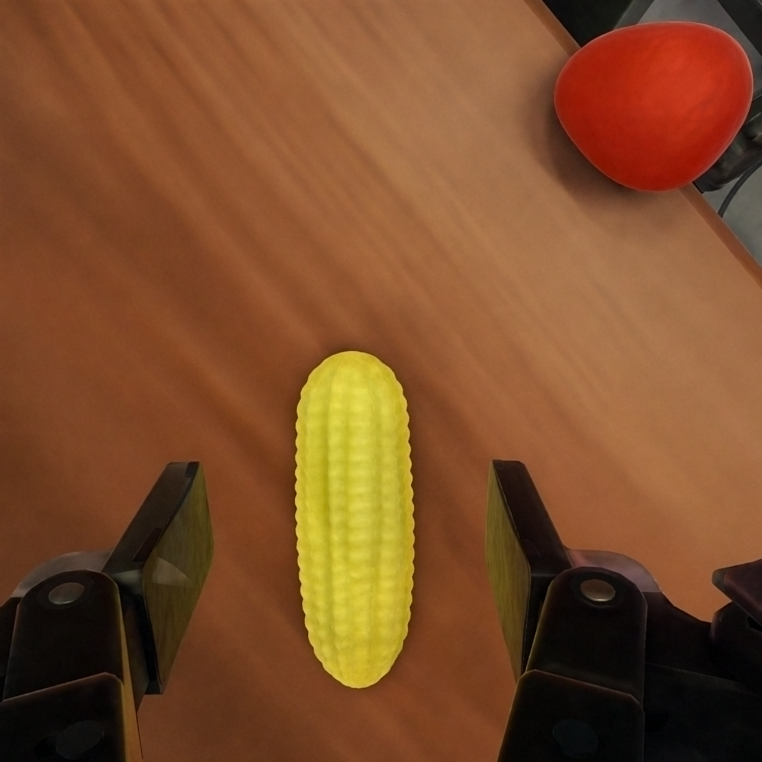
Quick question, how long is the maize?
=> Approx. 90mm
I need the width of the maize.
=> Approx. 32mm
